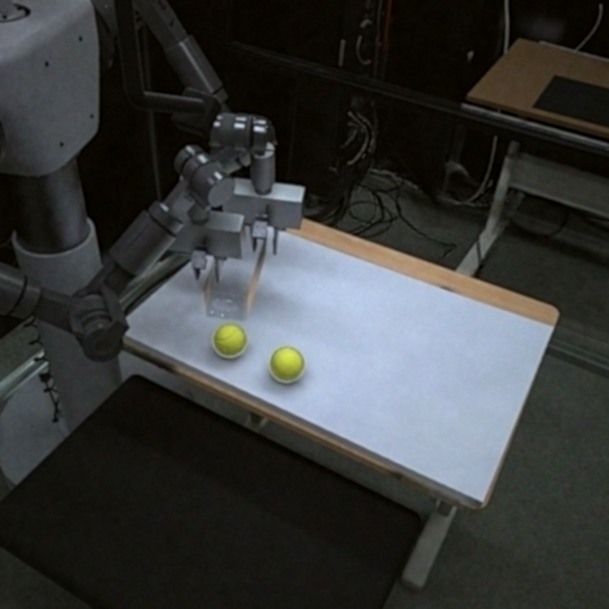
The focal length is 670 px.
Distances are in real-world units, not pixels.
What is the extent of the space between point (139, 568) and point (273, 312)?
56.6cm

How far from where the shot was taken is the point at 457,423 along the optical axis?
125.5 centimetres

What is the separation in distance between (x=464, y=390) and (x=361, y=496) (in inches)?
11.44

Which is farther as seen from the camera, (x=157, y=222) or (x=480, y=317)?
(x=480, y=317)

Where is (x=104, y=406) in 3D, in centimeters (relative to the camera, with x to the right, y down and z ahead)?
(-43.7, 22.2, 147.0)

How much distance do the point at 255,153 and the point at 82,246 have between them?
39.5 cm

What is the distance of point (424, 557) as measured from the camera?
1.786 meters

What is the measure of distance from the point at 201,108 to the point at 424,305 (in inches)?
35.52

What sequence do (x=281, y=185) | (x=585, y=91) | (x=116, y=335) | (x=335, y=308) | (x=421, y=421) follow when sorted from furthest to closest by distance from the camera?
(x=585, y=91)
(x=335, y=308)
(x=281, y=185)
(x=421, y=421)
(x=116, y=335)

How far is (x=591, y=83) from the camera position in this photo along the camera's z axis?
7.421 ft

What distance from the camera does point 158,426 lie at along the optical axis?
1.437 meters

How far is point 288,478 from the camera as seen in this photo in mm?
1357

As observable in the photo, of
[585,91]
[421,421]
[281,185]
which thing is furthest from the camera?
[585,91]

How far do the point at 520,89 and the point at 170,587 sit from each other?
72.43 inches

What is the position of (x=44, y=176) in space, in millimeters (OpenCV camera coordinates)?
(-466, -230, 1210)

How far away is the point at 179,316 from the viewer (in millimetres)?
1432

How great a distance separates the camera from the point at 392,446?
3.963 ft

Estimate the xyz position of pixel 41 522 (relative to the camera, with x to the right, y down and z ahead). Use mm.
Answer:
(-491, 408, 1258)

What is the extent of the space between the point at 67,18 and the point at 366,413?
85.3 cm

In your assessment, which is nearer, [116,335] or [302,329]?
[116,335]

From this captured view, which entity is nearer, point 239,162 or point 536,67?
point 239,162

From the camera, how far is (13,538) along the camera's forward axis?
1236 millimetres

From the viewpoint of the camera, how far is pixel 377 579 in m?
1.210
